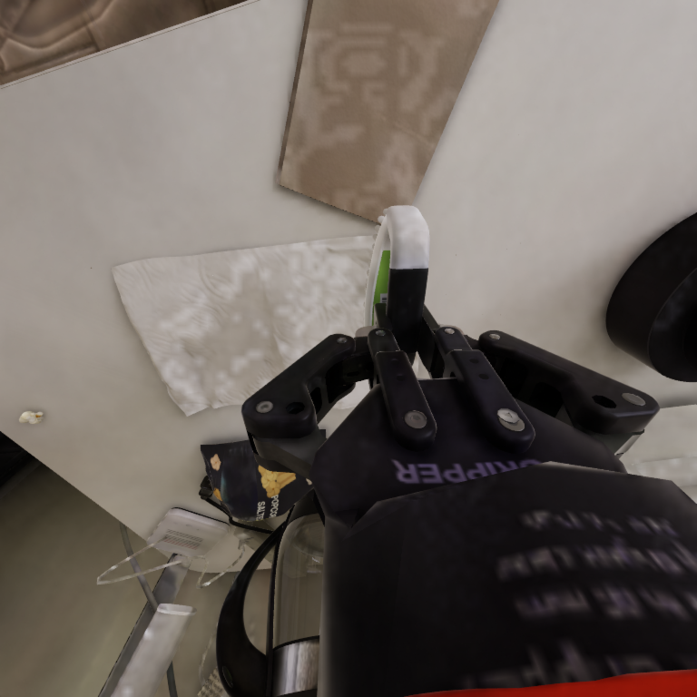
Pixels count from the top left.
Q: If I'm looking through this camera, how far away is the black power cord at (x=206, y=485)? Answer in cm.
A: From the lens, the black power cord at (x=206, y=485) is about 39.8 cm away.
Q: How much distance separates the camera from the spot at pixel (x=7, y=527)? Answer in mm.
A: The distance between the lens and the spot at pixel (x=7, y=527) is 864 mm.
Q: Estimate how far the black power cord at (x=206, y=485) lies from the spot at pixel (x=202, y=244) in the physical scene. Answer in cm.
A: The 3D distance between the spot at pixel (x=202, y=244) and the black power cord at (x=206, y=485) comes to 35.2 cm.
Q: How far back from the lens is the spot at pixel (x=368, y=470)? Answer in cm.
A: In camera coordinates, the spot at pixel (x=368, y=470) has a depth of 6.6 cm.
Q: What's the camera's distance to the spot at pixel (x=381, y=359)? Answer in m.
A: The spot at pixel (x=381, y=359) is at a depth of 0.097 m.
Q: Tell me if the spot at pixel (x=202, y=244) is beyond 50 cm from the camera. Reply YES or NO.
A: NO
